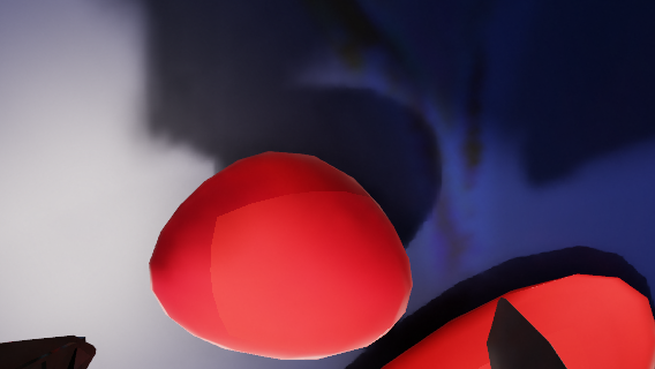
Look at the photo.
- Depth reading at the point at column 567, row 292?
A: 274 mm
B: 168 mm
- B
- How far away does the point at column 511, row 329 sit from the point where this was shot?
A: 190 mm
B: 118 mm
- B
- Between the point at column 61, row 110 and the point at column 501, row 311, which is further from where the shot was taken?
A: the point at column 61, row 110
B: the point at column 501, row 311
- A
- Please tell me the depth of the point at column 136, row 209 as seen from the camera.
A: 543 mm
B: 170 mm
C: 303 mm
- B
